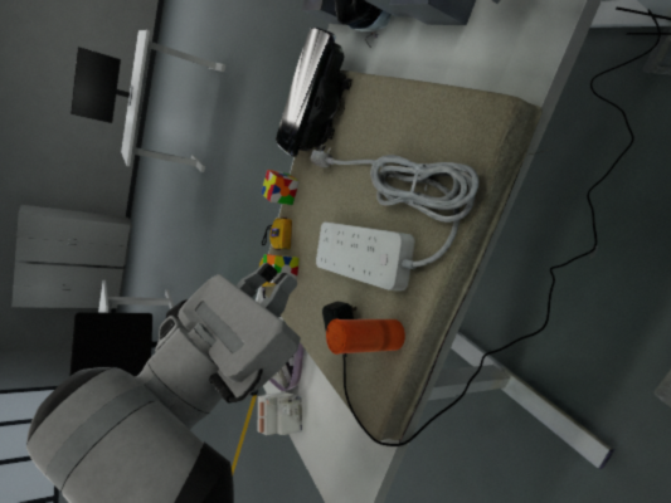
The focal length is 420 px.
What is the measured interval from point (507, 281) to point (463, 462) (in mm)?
638

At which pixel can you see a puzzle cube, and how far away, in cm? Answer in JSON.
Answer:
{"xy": [281, 185], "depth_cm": 89.3}

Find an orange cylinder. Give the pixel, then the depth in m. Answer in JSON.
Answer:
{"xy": [388, 331], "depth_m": 0.590}

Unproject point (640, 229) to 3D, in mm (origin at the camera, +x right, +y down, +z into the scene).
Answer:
(765, -56, 1080)

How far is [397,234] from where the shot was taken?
0.597m

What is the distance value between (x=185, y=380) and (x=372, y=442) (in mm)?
398

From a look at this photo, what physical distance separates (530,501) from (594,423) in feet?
1.065

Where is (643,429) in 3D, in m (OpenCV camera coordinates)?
(0.744, 0.429, 1.038)

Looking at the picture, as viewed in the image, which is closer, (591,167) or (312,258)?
(312,258)

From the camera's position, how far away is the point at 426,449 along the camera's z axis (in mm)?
1595

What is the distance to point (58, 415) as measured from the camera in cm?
32.6

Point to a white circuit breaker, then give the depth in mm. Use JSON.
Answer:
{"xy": [283, 416], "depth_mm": 871}

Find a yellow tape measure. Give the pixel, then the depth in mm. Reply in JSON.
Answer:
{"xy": [282, 235], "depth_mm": 908}

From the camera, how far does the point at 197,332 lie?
45.7cm

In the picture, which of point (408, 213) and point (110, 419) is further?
point (408, 213)

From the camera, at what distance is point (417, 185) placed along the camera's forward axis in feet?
2.007

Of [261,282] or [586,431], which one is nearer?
[261,282]

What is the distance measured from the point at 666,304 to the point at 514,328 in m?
0.408

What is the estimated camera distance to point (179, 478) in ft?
1.061

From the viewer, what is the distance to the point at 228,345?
0.434 metres

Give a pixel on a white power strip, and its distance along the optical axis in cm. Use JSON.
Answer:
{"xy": [370, 253], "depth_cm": 64.3}

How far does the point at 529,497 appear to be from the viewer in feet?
4.119
